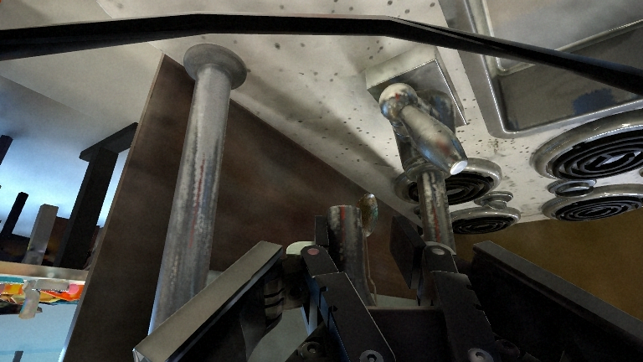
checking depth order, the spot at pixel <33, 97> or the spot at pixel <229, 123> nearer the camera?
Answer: spot at pixel <229, 123>
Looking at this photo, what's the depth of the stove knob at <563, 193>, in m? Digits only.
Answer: 0.417
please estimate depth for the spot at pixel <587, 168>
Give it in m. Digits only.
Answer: 0.343
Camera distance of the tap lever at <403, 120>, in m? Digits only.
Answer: 0.190
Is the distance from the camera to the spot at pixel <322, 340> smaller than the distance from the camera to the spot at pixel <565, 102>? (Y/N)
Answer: Y
